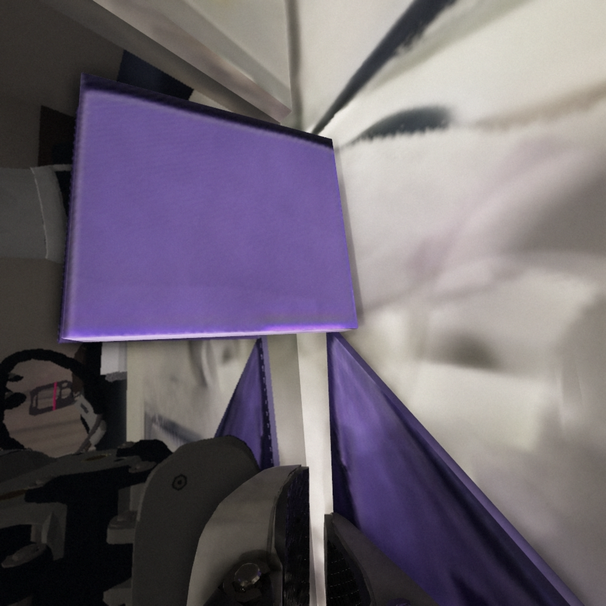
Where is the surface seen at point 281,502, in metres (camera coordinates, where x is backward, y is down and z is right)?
(-0.065, 0.049, -0.005)

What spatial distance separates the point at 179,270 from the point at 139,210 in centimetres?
1.8

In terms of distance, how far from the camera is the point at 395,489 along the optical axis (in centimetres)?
7.9

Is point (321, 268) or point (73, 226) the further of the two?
point (321, 268)

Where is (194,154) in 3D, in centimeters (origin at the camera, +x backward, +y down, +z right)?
(-7.8, -4.4, -3.2)

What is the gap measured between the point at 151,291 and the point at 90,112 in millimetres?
49

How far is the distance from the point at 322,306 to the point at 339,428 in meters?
0.04

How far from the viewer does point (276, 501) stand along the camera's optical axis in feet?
0.21

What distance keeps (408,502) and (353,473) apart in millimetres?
19

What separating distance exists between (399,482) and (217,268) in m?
0.08

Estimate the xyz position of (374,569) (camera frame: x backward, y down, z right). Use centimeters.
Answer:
(-6.9, 6.9, 1.8)

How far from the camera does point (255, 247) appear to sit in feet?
0.26

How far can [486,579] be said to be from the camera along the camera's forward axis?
0.06 metres

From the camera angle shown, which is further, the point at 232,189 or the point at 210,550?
the point at 232,189

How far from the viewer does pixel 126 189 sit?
6.8 centimetres

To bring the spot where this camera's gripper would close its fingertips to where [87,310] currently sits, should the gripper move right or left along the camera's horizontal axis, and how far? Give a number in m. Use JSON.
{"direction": "left", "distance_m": 0.052}

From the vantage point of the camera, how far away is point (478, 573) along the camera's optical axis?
6.4cm

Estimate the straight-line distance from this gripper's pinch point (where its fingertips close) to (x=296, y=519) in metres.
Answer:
0.04

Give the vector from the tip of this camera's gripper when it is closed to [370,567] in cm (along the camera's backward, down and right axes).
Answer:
(3.0, -1.4, 1.3)

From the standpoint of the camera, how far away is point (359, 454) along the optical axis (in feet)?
0.29

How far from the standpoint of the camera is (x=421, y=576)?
2.86 inches

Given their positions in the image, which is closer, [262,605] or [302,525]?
[262,605]

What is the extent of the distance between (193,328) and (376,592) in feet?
0.25

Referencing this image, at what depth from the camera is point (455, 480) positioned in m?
0.07
